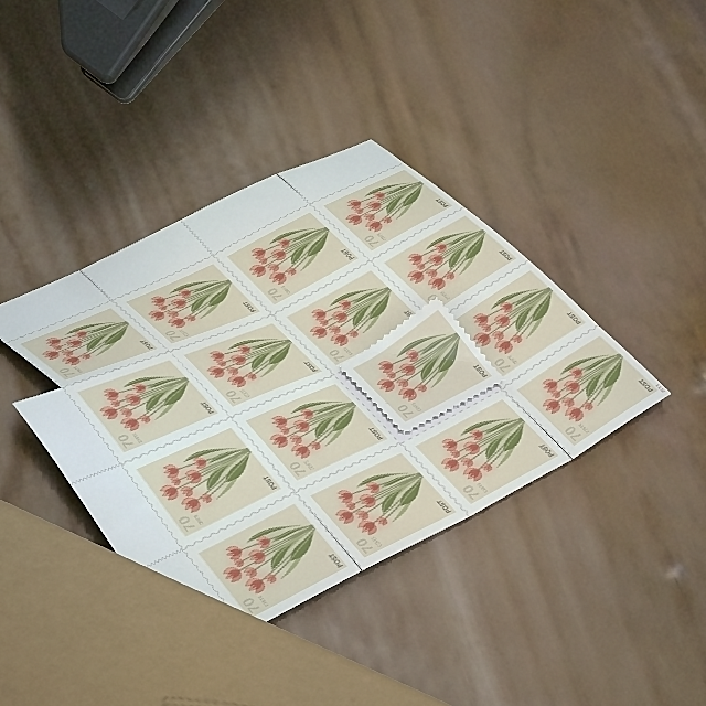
Comparing the surface at (693, 166) with the surface at (308, 638), the object at greater depth is the surface at (693, 166).
The straight-line distance between the surface at (317, 170) and the single postage stamp at (407, 368) is 6.5 cm.
In camera coordinates, the single postage stamp at (407, 368) has a depth of 45.6 cm.
